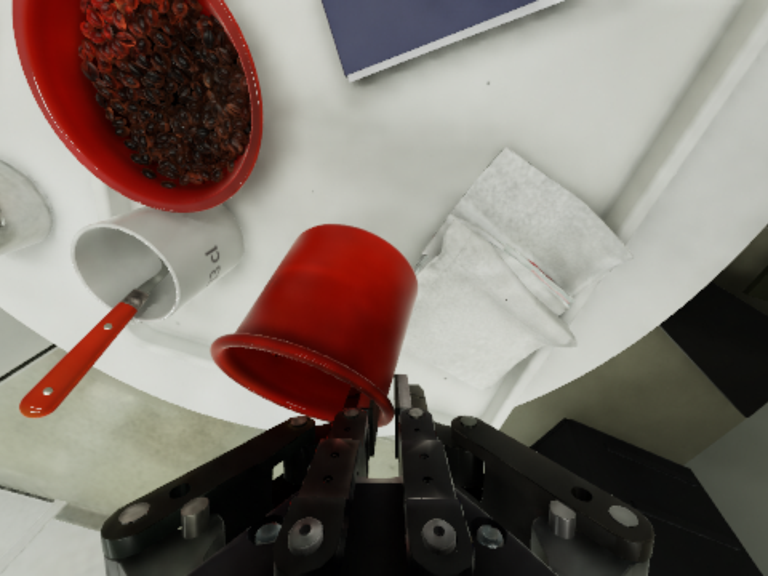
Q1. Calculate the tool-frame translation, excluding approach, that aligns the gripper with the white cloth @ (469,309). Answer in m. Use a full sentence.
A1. It's 0.076 metres right and 0.012 metres up in the gripper's frame.

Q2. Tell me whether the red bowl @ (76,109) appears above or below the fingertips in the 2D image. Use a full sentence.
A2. In the 2D image, the red bowl @ (76,109) is above the fingertips.

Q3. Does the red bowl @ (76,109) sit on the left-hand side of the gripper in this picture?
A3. yes

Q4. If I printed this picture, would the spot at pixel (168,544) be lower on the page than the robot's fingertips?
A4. Yes.

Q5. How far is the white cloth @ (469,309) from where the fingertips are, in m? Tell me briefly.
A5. The white cloth @ (469,309) lies roughly 0.167 metres from the fingertips.

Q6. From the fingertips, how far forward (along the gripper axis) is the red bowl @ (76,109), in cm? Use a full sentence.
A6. Projected onto the approach axis, the distance from the fingertips to the red bowl @ (76,109) comes to 9.8 centimetres.

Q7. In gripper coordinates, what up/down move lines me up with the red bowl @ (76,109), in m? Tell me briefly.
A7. Go 0.172 metres up.

